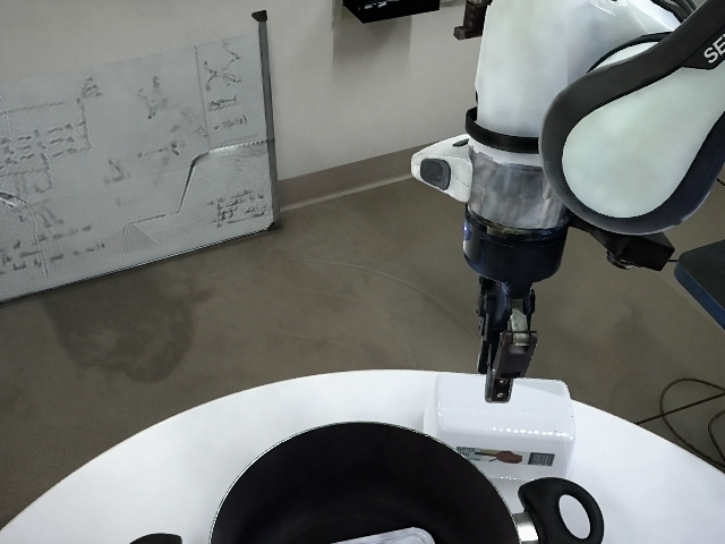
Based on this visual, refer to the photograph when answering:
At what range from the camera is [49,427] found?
5.674 ft

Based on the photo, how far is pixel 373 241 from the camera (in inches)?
88.14

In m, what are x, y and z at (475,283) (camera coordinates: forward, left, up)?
(2.139, -0.284, -0.030)

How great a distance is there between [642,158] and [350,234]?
181.4 centimetres

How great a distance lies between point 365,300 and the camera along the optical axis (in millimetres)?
2068

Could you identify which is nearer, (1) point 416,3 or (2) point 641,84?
(2) point 641,84

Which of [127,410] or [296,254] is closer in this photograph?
[127,410]

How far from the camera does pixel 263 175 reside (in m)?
2.150

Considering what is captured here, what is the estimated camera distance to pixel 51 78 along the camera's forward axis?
5.836ft

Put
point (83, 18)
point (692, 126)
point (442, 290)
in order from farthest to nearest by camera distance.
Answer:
point (442, 290), point (83, 18), point (692, 126)

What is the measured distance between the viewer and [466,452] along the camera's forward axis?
820 mm

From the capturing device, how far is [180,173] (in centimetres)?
203.8

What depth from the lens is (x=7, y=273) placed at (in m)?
1.954

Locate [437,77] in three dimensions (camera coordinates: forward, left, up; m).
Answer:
(2.295, -0.204, 0.526)

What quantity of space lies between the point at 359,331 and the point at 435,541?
1217 mm

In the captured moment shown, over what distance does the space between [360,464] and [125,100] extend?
1.336 meters

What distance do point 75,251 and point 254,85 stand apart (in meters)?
0.578
